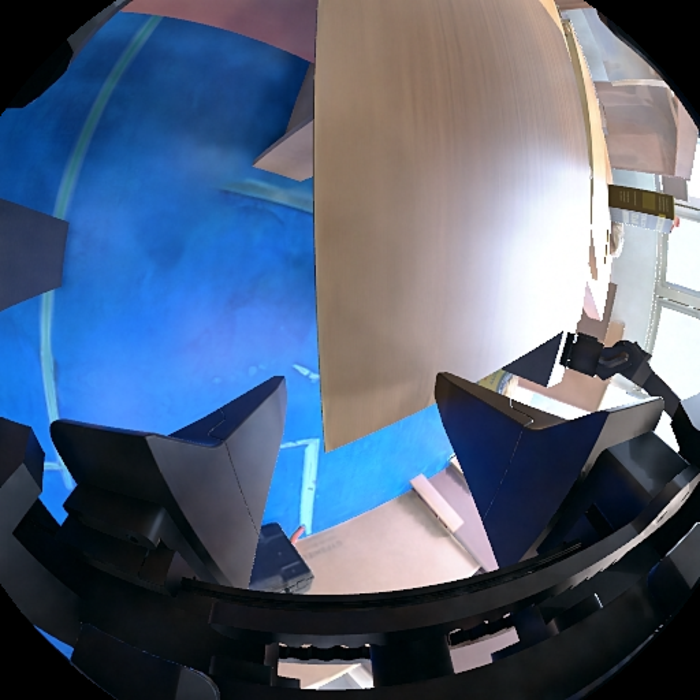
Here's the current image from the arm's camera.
Prompt: Is the rectangular sheet at <449, 256> located more distant from the camera compared to the surface at <218, 78>?
Response: No.

Prompt: Please estimate how far the surface at <81, 271> lies from the rectangular sheet at <449, 256>. Tell me briefly.
Response: Looks like 707 millimetres.

Prompt: Along the viewing direction, how far away is the surface at <455, 425>? Tell me briefly.
Response: Depth: 90 millimetres.

Prompt: Is the distance from the camera to the surface at <186, 332> greater than the distance to the surface at <362, 263>?
Response: Yes.

